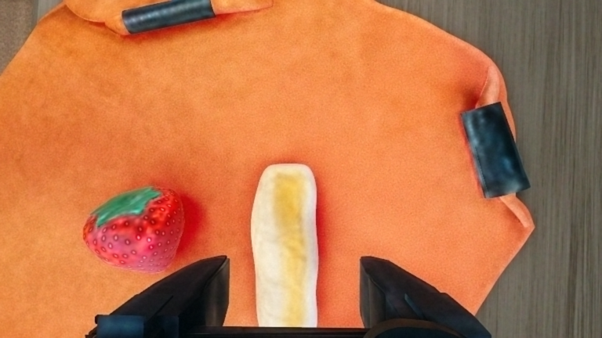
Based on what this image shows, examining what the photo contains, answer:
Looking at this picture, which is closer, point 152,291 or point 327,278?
point 152,291

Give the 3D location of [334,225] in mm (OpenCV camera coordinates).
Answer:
(19, 32, 144)

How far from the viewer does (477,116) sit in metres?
0.14

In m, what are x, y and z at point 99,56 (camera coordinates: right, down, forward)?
(-0.114, -0.064, 0.146)

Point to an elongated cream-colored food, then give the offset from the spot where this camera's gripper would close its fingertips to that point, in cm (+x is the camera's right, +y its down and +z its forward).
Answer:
(284, 242), offset (-0.5, -1.1, 1.6)

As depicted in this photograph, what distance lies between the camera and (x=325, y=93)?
14.5 cm

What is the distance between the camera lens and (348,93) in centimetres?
14.5

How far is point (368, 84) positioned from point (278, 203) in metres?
0.08

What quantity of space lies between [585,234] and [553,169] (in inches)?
1.63

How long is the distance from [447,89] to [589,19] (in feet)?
0.31

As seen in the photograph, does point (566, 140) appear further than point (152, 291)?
Yes

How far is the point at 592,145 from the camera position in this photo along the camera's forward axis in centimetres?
14.8

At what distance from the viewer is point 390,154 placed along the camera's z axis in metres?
0.14

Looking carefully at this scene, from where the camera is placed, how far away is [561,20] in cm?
14.9

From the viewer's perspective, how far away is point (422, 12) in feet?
0.49

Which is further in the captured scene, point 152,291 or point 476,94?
point 476,94

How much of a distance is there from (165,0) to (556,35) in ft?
0.73

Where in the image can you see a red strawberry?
(133,235)

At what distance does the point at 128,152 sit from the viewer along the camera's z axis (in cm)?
14.5
